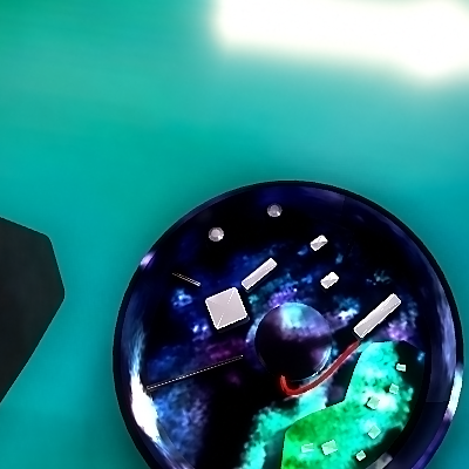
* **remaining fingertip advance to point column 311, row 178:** 1.4 in
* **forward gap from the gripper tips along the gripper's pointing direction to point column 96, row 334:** 0.4 in
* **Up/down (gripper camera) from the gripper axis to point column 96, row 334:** Down
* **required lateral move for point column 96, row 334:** Left
